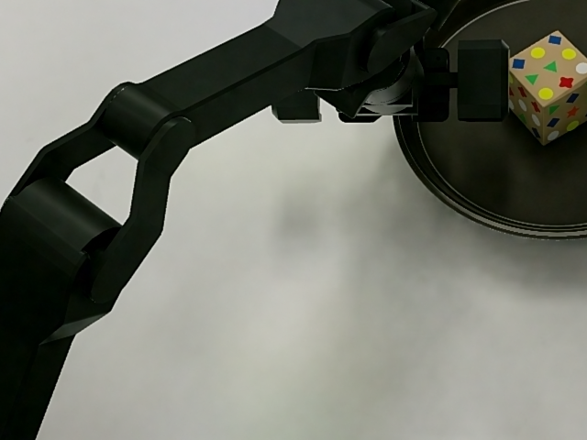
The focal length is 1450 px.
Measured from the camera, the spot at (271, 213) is 123.8 cm away.
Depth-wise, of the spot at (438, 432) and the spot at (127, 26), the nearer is the spot at (438, 432).
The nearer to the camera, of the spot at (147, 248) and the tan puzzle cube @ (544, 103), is the spot at (147, 248).
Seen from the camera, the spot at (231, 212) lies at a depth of 124.4 cm.
